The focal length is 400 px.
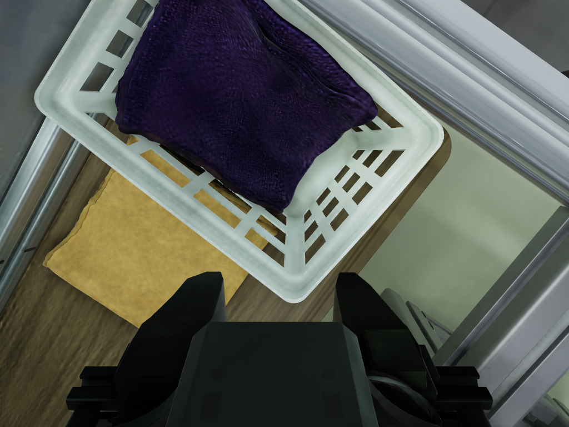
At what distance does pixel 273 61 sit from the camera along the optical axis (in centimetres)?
17.2

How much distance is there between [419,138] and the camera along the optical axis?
169 millimetres

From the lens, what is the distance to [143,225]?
23.1cm

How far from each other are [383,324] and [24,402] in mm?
277

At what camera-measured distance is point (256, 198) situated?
217 mm

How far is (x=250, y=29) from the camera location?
0.532ft

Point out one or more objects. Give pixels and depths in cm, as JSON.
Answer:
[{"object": "purple towel", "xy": [251, 120], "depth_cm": 20.5}, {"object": "white basket", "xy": [68, 115], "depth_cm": 17.7}]

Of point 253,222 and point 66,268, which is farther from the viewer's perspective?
point 66,268

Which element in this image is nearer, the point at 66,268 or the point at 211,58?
the point at 211,58

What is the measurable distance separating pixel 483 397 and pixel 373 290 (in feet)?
0.13

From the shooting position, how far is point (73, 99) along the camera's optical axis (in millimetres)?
178

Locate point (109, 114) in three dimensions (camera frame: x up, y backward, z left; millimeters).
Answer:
(48, -191, 84)

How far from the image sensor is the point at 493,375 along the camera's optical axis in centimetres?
20.8

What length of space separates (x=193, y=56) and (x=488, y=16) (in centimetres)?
106.2

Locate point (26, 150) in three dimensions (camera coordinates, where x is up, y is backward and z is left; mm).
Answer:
(31, -195, 126)

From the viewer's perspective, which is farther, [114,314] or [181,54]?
[114,314]

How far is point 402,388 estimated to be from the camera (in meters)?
0.08

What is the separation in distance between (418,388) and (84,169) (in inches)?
8.58
